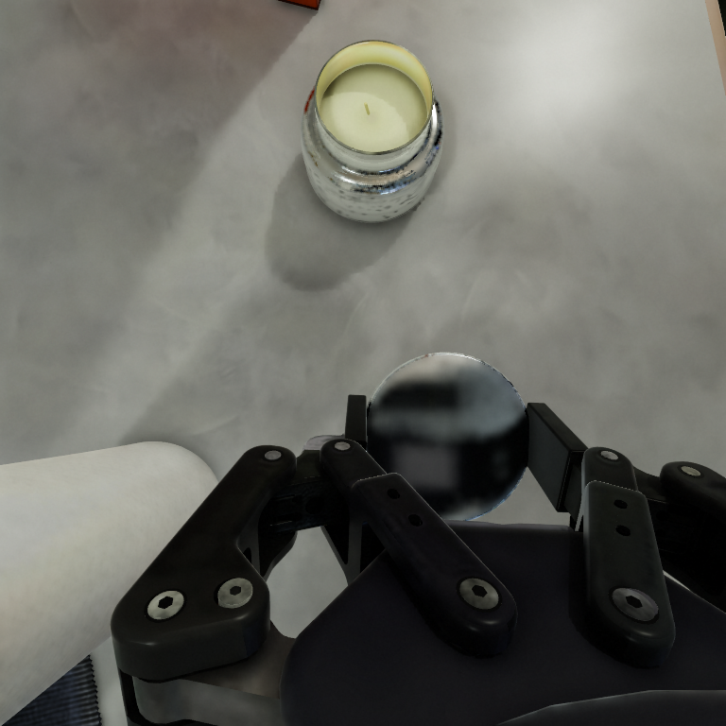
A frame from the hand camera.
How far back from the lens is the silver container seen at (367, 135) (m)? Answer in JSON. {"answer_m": 0.225}
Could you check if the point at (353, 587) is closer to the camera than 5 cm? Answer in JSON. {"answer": false}
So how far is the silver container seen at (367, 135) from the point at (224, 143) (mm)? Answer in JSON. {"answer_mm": 101}
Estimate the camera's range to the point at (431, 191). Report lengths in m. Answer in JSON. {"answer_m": 0.269}
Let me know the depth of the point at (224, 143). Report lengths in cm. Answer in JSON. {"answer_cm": 27.0}
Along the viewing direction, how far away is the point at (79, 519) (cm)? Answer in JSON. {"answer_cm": 14.4}
